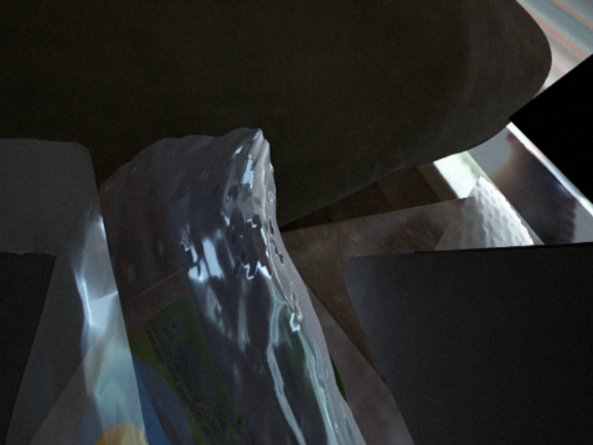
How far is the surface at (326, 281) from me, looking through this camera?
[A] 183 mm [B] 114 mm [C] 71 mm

[A]

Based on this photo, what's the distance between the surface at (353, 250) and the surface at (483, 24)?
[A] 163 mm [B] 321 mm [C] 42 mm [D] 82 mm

[A]

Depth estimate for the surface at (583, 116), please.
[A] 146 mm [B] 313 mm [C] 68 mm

[A]

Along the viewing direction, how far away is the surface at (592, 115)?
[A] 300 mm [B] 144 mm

[B]

